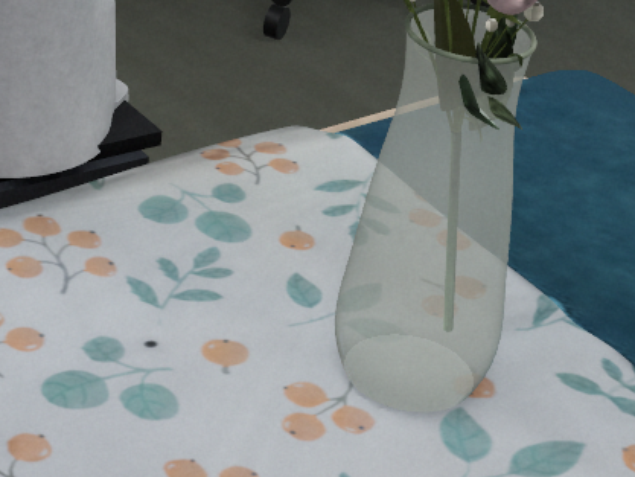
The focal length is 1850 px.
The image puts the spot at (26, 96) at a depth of 111.2 cm.
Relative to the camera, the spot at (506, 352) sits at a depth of 104.3 cm.
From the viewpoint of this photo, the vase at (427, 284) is 93.5 cm away.
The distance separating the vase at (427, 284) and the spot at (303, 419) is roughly 9.9 cm.
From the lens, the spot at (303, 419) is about 96.5 cm away.
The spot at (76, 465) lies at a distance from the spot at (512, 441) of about 23.0 cm.
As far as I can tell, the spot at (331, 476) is 92.8 cm from the camera.
